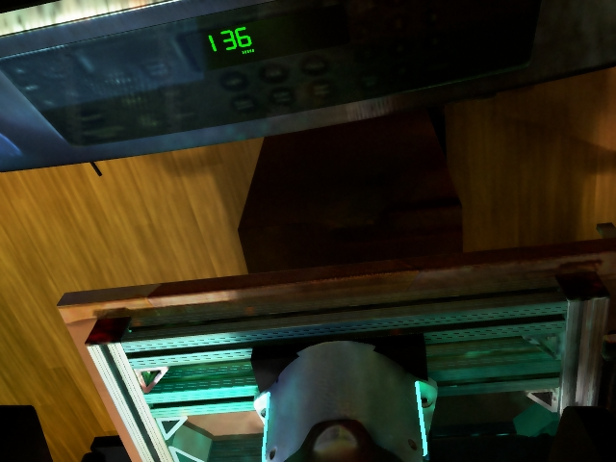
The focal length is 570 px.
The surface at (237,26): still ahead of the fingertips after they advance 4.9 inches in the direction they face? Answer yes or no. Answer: yes
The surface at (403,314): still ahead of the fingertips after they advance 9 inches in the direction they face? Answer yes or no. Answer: yes
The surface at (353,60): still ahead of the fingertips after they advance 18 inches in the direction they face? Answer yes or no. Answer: no
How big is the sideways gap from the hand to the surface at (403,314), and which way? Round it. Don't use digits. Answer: right four inches
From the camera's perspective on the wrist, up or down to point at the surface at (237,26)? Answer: up
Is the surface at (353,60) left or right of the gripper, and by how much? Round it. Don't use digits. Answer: right one inch
